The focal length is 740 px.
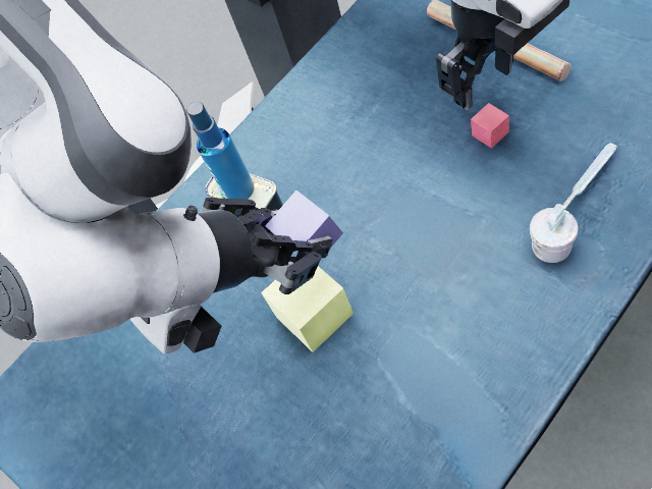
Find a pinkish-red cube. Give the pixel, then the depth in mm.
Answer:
[486,121], 969 mm

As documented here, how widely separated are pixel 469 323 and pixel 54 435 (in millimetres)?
525

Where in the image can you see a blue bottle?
[212,147]

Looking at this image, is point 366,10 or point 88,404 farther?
point 366,10

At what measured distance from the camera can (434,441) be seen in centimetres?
81.1

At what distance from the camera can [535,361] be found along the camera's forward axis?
83.2 cm

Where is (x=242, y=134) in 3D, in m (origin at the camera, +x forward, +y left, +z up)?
(1.091, 0.123, 0.162)

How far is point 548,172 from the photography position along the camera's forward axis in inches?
37.46

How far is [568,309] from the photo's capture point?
0.855m

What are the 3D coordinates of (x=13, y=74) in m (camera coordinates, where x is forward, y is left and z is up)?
(0.958, 0.405, 0.220)

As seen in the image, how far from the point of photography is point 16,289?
0.507m

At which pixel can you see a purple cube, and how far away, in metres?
(295,211), 0.763 metres

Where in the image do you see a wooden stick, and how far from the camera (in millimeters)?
(537, 55), 1019 millimeters

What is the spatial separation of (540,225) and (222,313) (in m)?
0.408

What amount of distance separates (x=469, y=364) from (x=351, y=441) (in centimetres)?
16.0

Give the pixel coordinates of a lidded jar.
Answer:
(551, 255)

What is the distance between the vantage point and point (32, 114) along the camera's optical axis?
0.542 metres

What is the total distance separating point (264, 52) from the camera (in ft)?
4.562

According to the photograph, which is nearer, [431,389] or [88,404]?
[431,389]

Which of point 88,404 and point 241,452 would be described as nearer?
point 241,452

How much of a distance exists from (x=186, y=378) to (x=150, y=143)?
477 millimetres

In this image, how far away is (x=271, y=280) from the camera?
0.956 metres
